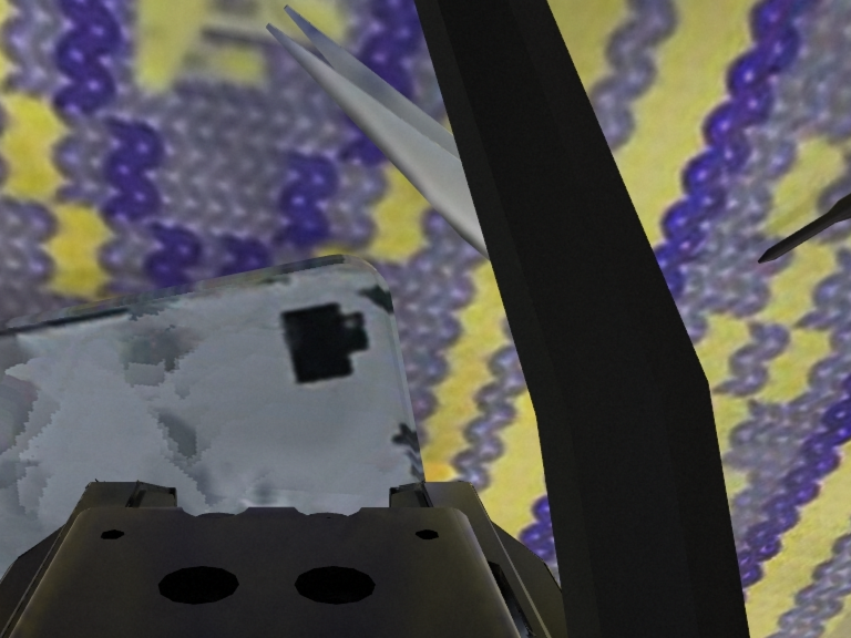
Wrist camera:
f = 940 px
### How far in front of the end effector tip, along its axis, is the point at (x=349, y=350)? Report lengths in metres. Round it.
0.03

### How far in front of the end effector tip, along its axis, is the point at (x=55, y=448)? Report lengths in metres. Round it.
0.04

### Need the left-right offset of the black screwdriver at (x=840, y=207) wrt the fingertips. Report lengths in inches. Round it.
right 4

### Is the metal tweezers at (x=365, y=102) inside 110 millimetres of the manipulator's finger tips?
Yep

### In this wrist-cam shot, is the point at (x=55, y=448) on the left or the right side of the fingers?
left

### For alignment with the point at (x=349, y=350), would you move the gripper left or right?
right

